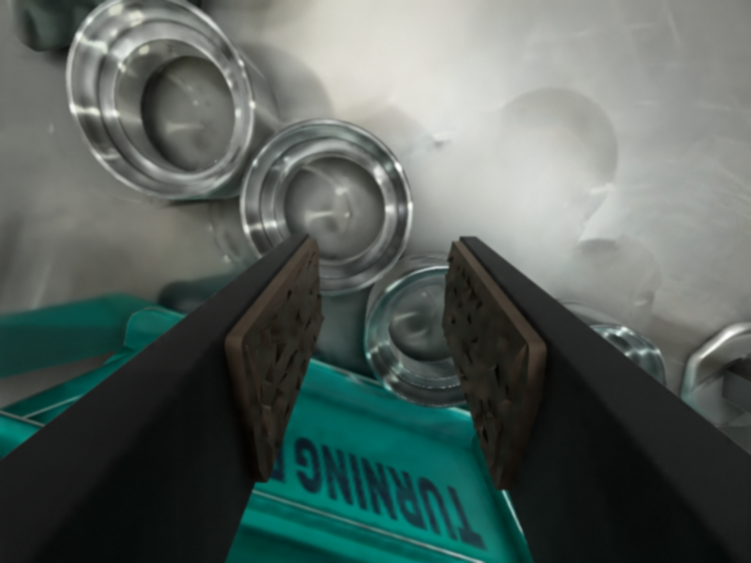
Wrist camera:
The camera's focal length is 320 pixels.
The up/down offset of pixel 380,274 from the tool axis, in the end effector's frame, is 2 centimeters down.
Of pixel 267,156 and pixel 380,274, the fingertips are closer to pixel 380,274.
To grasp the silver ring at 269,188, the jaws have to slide left.
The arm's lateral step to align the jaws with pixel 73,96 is 12 centimeters to the left.
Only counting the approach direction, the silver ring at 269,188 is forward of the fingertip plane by 7 centimeters.
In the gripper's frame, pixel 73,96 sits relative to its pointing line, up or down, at 5 centimeters up.
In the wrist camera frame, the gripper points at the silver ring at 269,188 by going up.
